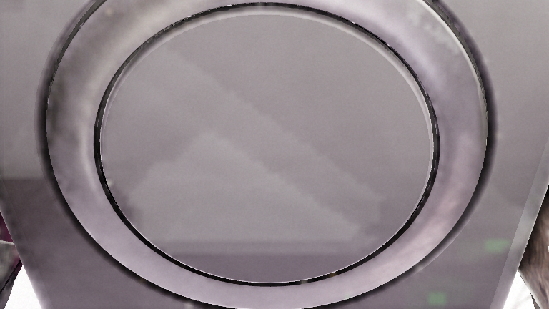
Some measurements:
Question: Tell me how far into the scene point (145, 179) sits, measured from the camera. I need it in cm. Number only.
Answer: 6.5

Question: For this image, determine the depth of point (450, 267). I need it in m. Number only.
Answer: 0.074

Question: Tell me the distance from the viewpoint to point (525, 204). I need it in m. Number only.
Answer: 0.067

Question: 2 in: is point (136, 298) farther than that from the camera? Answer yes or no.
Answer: Yes.

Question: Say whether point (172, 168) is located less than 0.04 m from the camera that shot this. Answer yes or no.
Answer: No.

